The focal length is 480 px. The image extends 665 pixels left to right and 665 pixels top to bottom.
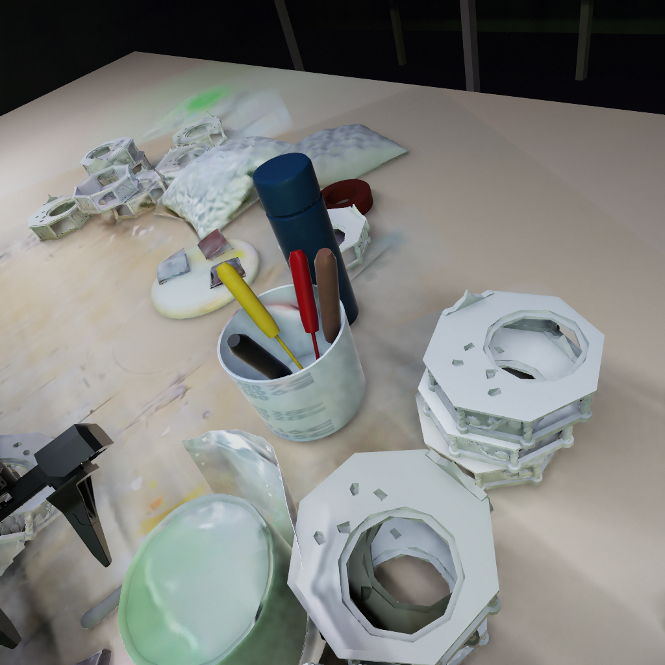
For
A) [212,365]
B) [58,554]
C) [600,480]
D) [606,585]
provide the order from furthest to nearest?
[212,365], [58,554], [600,480], [606,585]

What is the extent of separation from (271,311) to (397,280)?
0.18 metres

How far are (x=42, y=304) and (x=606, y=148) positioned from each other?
2.979 feet

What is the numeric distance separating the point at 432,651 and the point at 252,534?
12.2 cm

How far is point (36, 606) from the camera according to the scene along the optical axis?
1.410 ft

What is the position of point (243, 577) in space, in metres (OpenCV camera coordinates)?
(-0.053, 0.144, 0.283)

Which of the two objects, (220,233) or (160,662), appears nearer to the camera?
(160,662)

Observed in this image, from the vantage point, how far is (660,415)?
396 mm

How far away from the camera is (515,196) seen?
0.66 metres

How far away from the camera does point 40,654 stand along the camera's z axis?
0.40 metres

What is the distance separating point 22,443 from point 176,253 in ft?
1.14

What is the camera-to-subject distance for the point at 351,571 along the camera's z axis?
12.04 inches

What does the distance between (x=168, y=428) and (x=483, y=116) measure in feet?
2.39

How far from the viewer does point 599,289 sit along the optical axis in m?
0.50

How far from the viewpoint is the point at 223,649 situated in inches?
10.16

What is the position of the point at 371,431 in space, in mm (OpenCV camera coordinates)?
(37, 95, 461)

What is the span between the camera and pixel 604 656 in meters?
0.30

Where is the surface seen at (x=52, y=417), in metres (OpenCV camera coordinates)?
(-0.350, 0.107, 0.600)

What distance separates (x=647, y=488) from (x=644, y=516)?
23mm

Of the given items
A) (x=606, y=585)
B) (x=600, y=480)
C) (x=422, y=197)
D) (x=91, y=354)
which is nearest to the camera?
(x=606, y=585)

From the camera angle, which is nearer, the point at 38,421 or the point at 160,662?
the point at 160,662

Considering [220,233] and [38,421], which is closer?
[38,421]

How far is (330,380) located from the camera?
42.1cm
